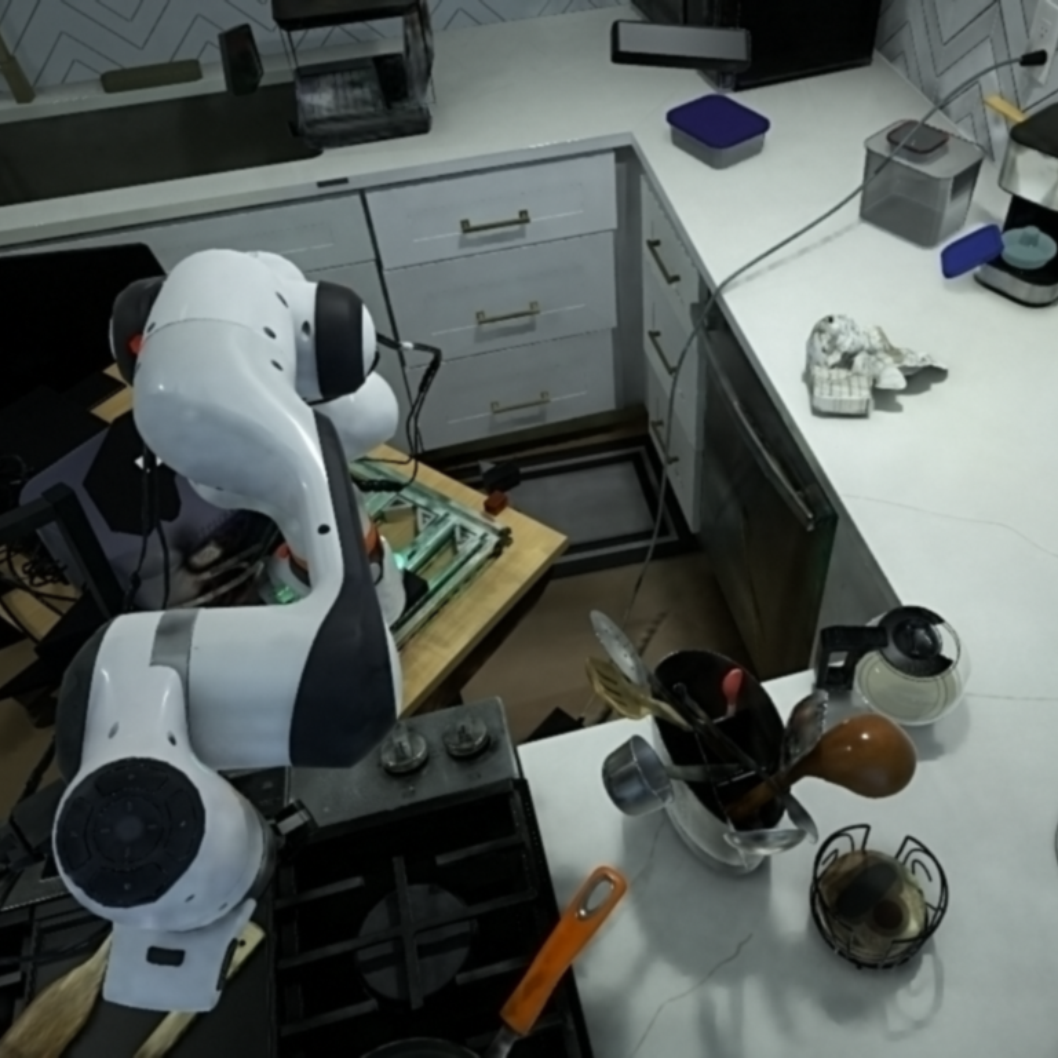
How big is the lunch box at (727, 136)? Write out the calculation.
True size ≈ 19.6 cm
Edges: (673, 108), (758, 153)
Size in pixels = √((758 − 673)² + (153 − 108)²) = 96 px
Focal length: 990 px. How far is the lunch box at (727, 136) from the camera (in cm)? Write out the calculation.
Distance from the camera = focal length × true size ÷ size in pixels = 990 × 19.6 ÷ 96 = 202.1 cm
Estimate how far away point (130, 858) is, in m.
0.48
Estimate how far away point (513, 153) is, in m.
2.02
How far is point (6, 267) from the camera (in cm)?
166.4
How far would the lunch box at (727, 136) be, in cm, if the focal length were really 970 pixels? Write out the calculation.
Distance from the camera = focal length × true size ÷ size in pixels = 970 × 19.6 ÷ 96 = 198.0 cm
